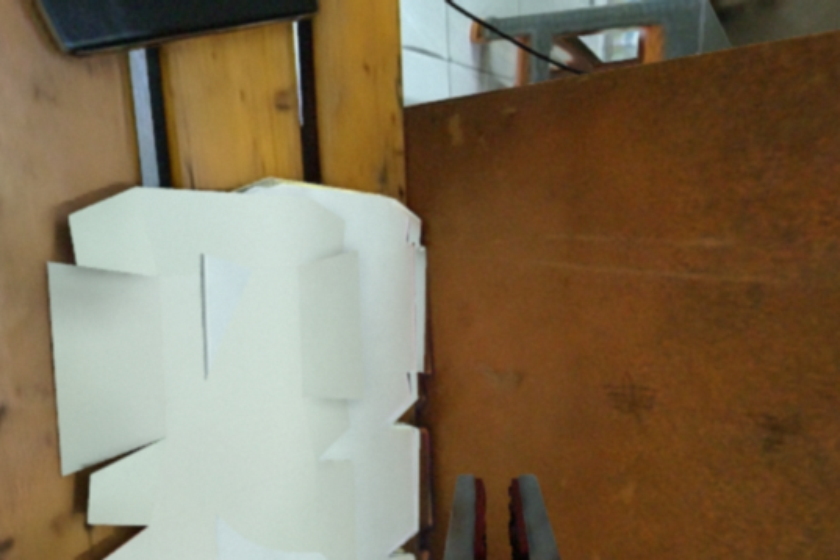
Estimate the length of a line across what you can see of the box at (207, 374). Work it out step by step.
Physical span ≈ 18.2 cm
Edges: (54, 374), (364, 374)
Span in the image = 364 - 54 = 310 px
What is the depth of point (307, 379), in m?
0.382
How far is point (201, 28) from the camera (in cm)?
31.8
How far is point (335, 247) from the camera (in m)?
0.397
